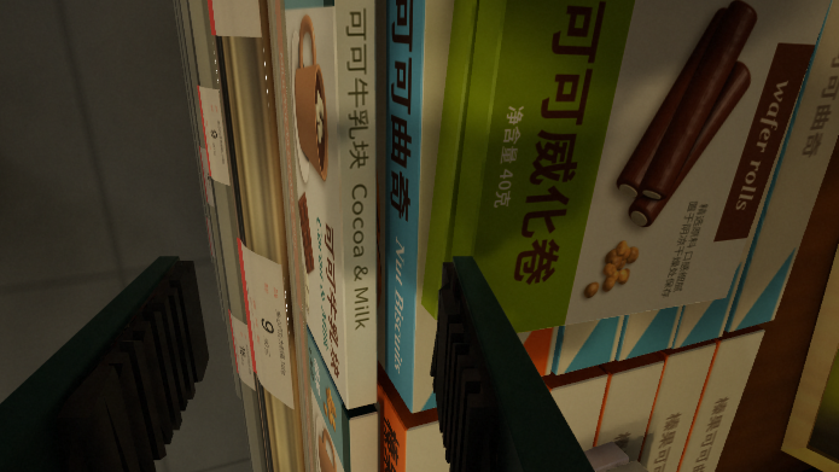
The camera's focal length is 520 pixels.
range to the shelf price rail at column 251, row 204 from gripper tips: 14.6 cm
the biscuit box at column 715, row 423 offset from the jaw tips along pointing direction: 9.6 cm
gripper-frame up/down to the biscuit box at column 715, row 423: down 11.5 cm
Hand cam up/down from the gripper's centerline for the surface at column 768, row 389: down
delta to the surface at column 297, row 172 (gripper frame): left 1.9 cm; up 0.1 cm; forward 10.7 cm
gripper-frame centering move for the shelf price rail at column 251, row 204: left 4.5 cm; down 2.2 cm
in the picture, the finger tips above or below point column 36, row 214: below
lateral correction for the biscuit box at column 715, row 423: right
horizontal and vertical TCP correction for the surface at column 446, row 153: right 3.0 cm; up 2.4 cm
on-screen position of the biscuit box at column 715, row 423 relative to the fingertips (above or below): below
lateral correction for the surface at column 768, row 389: right
